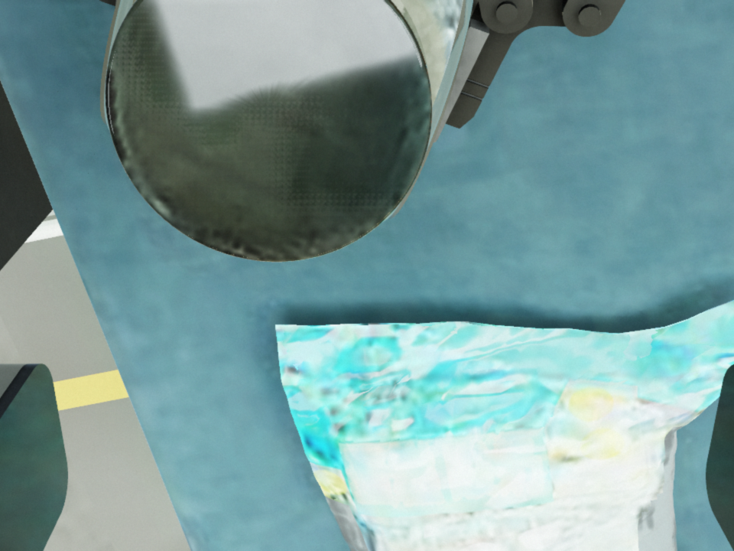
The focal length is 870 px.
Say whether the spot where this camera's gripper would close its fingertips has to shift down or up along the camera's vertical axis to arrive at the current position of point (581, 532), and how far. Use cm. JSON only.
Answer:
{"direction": "down", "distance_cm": 8.0}

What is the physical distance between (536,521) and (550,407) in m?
0.044

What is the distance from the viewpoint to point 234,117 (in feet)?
0.568

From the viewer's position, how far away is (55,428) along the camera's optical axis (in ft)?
0.369

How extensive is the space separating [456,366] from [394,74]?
172 mm

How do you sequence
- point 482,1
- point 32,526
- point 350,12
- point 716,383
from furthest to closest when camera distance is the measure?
point 716,383, point 482,1, point 350,12, point 32,526

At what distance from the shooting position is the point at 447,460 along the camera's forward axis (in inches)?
12.54

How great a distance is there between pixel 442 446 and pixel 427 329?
0.141ft

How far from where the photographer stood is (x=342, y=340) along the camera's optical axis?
32.3cm

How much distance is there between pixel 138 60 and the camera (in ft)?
0.551

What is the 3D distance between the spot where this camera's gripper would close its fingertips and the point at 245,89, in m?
0.079

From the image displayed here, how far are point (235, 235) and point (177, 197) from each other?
14 mm

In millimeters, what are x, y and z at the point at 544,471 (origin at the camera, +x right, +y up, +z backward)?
(65, -71, -319)

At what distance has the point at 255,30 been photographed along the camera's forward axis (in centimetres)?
16.6

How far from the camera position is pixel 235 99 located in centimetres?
17.2

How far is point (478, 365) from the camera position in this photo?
32.2 centimetres

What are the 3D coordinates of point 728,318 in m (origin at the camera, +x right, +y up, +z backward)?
(0.133, -0.016, -0.321)

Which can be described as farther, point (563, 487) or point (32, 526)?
point (563, 487)

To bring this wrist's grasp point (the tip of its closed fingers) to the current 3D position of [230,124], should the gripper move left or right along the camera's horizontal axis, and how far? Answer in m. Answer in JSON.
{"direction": "left", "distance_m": 0.030}

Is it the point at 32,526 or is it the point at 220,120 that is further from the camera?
the point at 220,120

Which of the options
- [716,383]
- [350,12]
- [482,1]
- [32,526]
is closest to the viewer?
[32,526]

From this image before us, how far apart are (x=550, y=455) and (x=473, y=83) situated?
0.501ft

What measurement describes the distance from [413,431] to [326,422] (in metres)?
0.033

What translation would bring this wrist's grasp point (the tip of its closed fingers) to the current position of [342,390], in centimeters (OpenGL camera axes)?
(-1.2, -2.6, -20.6)

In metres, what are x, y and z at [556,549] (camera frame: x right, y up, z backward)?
(0.071, -0.103, -0.327)

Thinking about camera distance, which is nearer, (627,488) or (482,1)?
(482,1)

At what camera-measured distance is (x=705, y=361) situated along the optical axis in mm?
319
